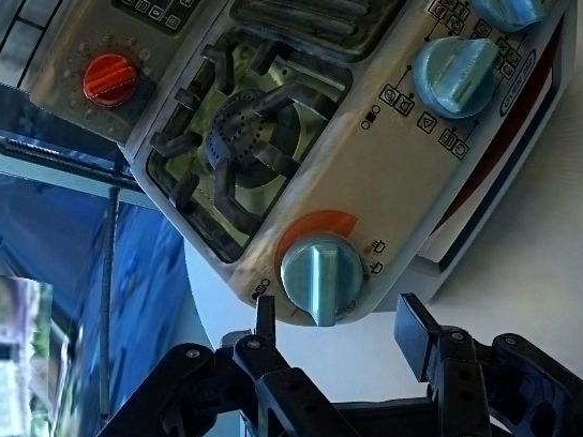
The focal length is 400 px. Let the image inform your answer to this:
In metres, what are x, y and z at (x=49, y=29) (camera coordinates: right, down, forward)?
(-0.187, -0.154, 0.248)

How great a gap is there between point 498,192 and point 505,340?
337mm

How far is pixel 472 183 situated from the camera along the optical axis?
0.234 metres

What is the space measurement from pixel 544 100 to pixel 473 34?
0.287 metres

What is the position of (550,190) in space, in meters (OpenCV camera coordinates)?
(0.330, -0.041, 0.431)

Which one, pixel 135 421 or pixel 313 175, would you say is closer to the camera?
pixel 135 421

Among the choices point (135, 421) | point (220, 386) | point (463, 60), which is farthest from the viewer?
point (463, 60)

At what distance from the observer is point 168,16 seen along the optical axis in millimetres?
272

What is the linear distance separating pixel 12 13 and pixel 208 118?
0.181m

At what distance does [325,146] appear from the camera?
0.190 m

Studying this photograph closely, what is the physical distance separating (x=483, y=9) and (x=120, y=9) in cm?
24.8

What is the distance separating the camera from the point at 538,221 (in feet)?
1.424

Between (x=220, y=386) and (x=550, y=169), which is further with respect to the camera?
(x=550, y=169)

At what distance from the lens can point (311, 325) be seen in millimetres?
208

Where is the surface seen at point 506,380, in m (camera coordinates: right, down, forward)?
(0.073, 0.053, 0.112)

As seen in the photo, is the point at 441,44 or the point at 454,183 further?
the point at 454,183

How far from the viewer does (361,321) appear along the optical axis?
1.787 feet

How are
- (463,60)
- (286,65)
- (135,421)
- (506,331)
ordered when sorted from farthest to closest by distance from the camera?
(506,331), (286,65), (463,60), (135,421)

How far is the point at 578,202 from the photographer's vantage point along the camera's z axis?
0.407m

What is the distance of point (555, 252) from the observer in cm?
41.4

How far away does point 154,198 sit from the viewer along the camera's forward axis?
0.260 meters

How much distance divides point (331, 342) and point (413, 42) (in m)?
0.473

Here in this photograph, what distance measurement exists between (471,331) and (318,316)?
364 mm
